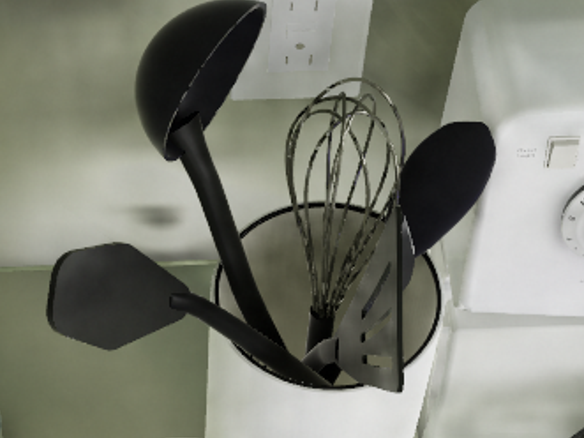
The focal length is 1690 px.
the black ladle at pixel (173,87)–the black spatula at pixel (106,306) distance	10.0 centimeters
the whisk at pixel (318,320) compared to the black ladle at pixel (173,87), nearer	the black ladle
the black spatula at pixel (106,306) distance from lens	72.0 centimeters
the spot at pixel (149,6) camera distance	87.5 centimeters
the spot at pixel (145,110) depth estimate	75.1 centimeters
